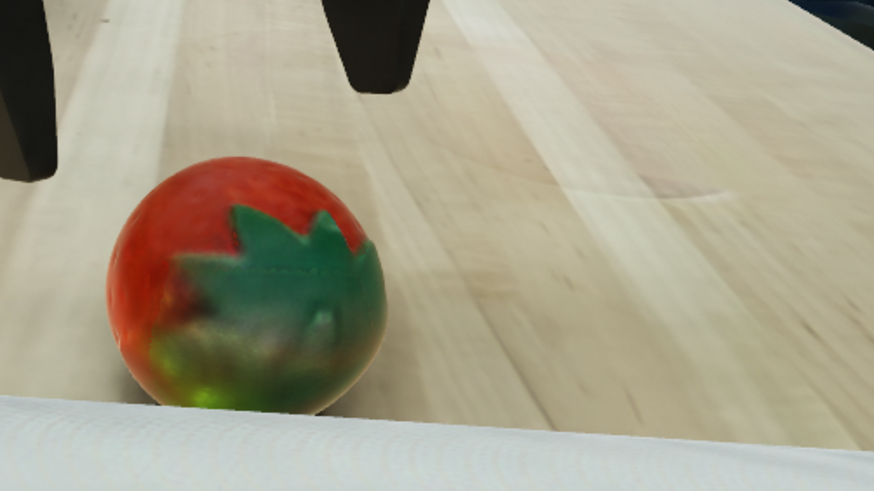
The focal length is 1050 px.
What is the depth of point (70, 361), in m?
0.180
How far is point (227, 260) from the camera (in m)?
0.151
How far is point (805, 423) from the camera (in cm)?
19.4
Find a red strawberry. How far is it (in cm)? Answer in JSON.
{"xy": [187, 286], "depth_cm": 15.1}
